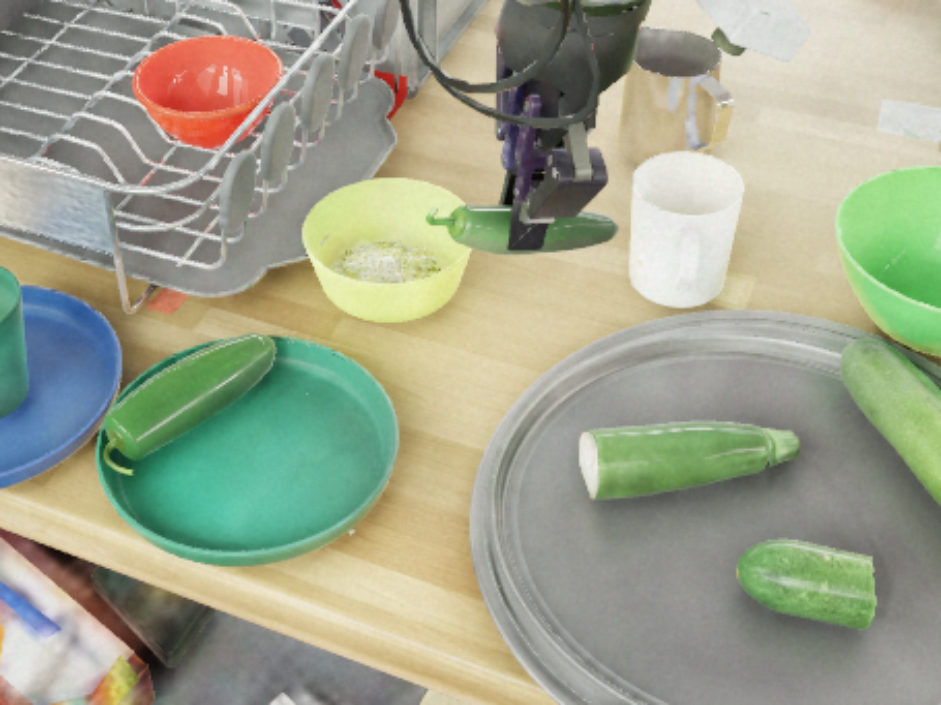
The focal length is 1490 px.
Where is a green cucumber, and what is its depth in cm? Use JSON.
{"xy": [468, 226], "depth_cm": 84.3}
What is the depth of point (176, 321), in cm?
103.4
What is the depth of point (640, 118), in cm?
112.4
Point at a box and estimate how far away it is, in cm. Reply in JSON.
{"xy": [87, 691], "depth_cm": 144.2}
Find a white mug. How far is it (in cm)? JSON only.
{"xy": [689, 255], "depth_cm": 95.1}
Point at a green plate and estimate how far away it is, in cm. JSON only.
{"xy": [296, 439], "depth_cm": 93.6}
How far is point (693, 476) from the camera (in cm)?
86.9
